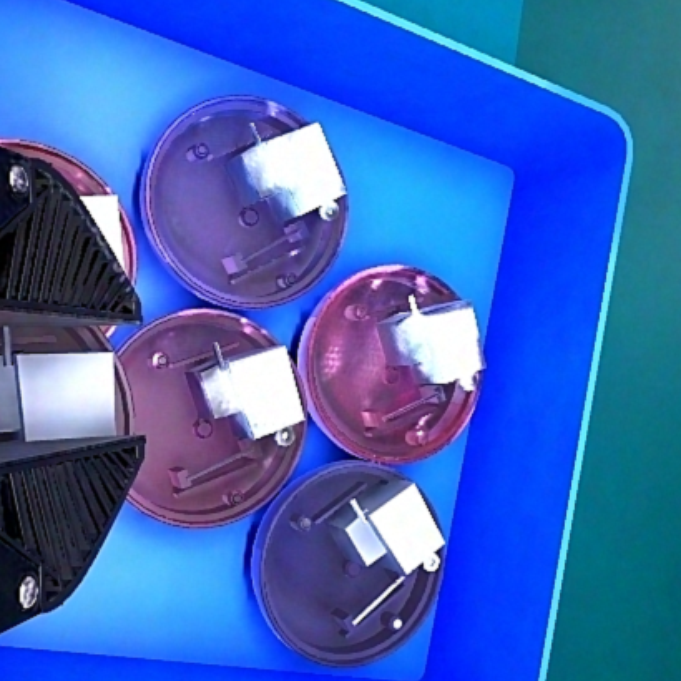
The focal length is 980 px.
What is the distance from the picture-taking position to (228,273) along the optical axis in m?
0.303

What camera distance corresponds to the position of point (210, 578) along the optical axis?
0.305 m

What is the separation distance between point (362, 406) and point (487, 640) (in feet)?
0.280

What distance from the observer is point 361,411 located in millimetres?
321

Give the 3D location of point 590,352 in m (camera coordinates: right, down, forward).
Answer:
(0.078, 0.004, 0.303)

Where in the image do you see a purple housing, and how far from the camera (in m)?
(259, 210), 0.309 m

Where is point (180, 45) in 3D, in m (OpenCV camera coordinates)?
(-0.049, -0.091, 0.307)

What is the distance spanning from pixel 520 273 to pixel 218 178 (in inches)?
4.35

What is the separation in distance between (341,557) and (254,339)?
0.252 ft

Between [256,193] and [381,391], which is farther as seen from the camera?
[381,391]

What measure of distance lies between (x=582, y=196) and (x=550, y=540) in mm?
113

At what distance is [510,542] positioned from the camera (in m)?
0.314

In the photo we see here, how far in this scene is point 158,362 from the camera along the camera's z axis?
286 millimetres

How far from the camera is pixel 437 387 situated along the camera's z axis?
0.321 meters

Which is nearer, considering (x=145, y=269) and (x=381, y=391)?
(x=145, y=269)

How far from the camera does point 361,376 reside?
1.053ft

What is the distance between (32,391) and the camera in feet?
0.625
